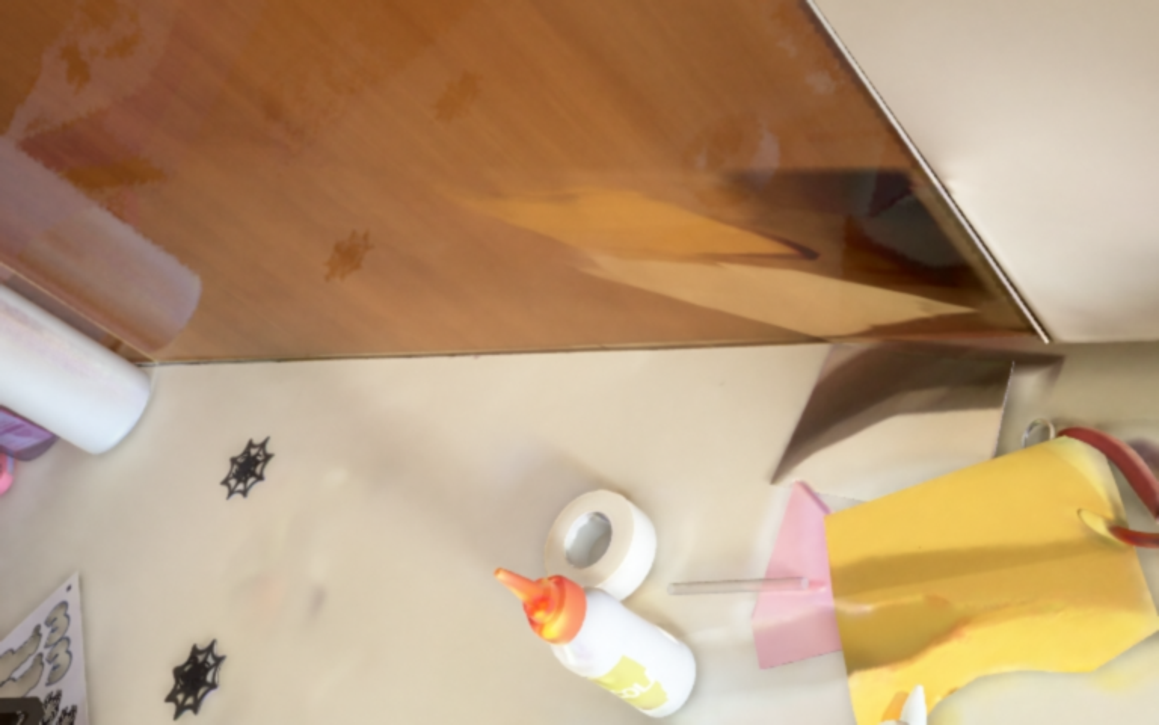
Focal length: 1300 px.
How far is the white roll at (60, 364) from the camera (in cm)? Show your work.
Physical span ≈ 9.5 cm
Edges: (28, 418), (81, 332)
Span in the image = √((81 − 28)² + (418 − 332)²) = 101 px
Depth = focal length × physical span / span in the image = 1300 × 9.5 / 101 = 122.3 cm
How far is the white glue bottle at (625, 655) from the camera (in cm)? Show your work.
Physical span ≈ 4.3 cm
Edges: (606, 690), (646, 620)
Span in the image = √((646 − 606)² + (690 − 620)²) = 81 px
Depth = focal length × physical span / span in the image = 1300 × 4.3 / 81 = 69.0 cm
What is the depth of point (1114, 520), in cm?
61.8
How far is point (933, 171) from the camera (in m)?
0.600
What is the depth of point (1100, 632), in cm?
59.6
